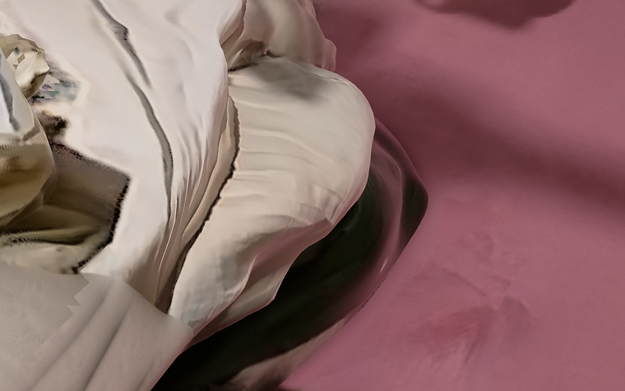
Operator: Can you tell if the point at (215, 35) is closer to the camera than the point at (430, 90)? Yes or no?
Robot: yes
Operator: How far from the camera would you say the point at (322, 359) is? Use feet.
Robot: 4.8 feet
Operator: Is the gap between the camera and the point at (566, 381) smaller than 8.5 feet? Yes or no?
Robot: yes
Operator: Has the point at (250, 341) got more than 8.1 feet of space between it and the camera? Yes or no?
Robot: no
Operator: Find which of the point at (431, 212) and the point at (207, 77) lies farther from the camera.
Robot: the point at (431, 212)
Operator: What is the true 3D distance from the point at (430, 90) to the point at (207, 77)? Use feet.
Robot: 1.2 feet
